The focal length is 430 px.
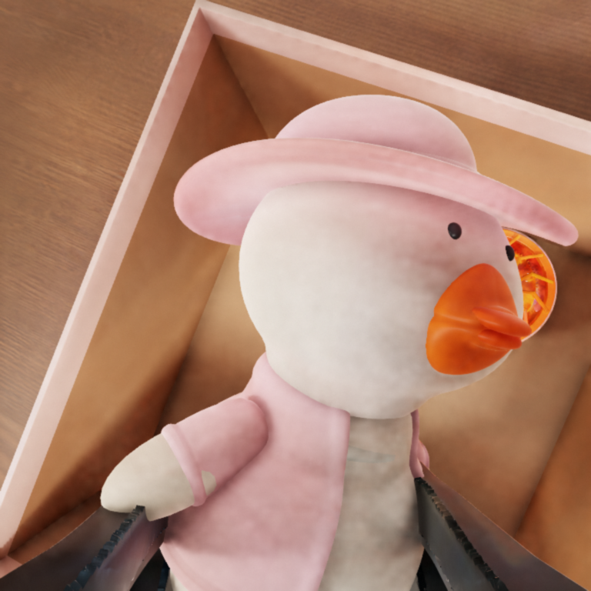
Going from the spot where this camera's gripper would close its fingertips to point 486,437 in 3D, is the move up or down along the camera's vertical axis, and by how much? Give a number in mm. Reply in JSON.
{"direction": "down", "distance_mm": 27}

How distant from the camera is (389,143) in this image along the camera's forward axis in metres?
0.067

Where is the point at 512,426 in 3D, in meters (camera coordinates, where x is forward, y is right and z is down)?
(0.199, 0.101, 0.061)

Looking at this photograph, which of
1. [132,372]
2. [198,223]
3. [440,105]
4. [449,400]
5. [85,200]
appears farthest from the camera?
[85,200]

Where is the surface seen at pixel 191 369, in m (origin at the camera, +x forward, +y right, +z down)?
(0.224, -0.054, 0.039)

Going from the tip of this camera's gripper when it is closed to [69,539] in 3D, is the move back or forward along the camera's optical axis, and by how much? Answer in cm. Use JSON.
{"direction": "back", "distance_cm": 3.6}

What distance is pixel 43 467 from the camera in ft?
0.458

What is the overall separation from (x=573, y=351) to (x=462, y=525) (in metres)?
0.168

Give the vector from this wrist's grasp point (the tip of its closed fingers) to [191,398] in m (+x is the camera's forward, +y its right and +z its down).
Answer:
(0.131, -0.054, 0.014)

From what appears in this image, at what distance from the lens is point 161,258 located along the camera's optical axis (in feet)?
0.523

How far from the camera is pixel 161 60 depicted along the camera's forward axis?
23.5 centimetres

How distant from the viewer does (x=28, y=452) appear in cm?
12.8

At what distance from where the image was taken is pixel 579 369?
0.195 metres

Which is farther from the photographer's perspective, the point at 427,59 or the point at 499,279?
the point at 427,59

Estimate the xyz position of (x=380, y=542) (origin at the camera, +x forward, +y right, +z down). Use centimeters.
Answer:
(6.9, 1.4, 3.9)

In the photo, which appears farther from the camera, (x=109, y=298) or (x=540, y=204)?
(x=109, y=298)

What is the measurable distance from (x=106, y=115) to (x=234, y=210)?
0.644 ft

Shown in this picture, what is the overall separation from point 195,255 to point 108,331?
0.182 feet

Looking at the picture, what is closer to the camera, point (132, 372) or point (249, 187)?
point (249, 187)

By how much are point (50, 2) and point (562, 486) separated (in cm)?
36.0

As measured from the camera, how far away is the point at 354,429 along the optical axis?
0.072 meters

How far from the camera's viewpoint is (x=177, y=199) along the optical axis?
7.6 cm

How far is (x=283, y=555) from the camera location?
64mm

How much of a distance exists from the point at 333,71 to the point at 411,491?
0.112 metres

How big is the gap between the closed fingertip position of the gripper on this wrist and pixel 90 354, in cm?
8.4

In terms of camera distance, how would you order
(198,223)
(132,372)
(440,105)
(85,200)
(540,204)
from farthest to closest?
(85,200) → (132,372) → (440,105) → (198,223) → (540,204)

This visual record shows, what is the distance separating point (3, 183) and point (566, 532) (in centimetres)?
32.6
